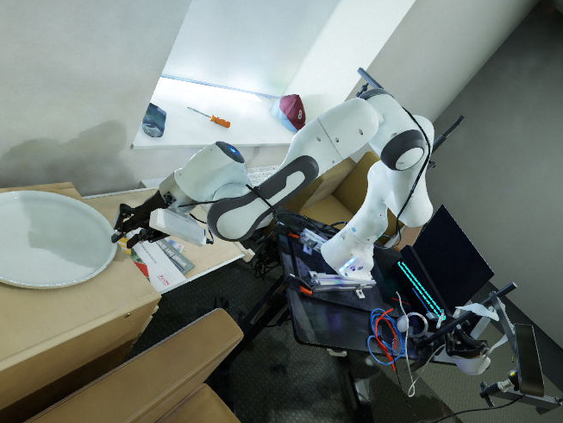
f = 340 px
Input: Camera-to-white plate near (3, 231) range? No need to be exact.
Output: Estimated at 77 cm.
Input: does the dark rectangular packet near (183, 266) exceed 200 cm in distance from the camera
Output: No.
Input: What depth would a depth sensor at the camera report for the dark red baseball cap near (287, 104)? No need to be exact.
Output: Roughly 198 cm from the viewpoint.
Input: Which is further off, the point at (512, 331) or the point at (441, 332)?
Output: The point at (441, 332) is further away.
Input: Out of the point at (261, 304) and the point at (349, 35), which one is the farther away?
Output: That's the point at (349, 35).
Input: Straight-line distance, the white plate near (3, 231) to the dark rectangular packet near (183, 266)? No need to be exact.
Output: Looks like 38 cm.
